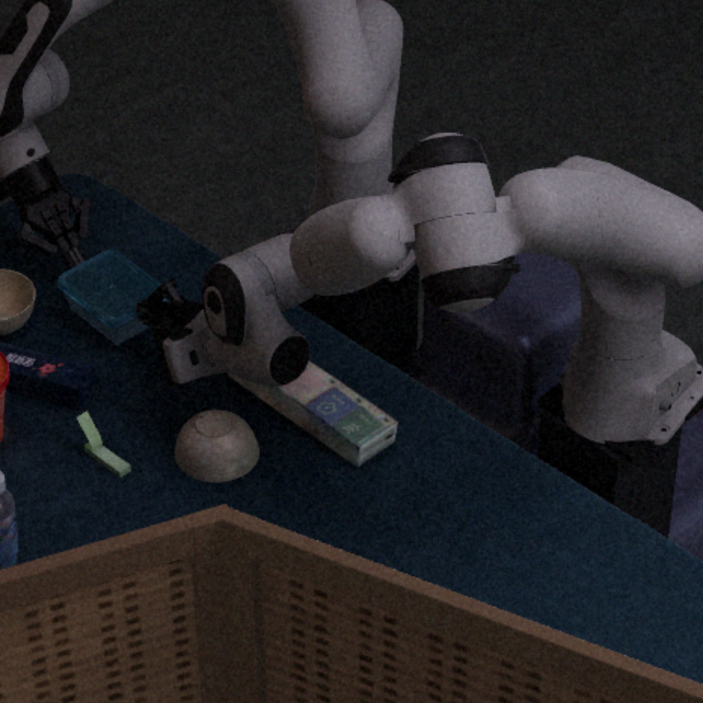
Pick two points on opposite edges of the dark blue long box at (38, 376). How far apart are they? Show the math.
Physical size ≈ 6.6 cm
Endpoints: (33, 398), (44, 353)
Apparent size = √((44 − 33)² + (398 − 353)²) = 46 px
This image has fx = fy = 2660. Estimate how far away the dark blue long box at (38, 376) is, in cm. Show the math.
Distance from the camera = focal length × physical size ÷ apparent size = 2660 × 6.6 ÷ 46 = 381.7 cm
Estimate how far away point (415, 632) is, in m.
2.172
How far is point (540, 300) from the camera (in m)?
3.817
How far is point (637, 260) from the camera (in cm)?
337.1
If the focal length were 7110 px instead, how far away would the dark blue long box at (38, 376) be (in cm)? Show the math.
Distance from the camera = focal length × physical size ÷ apparent size = 7110 × 6.6 ÷ 46 = 1020.1 cm
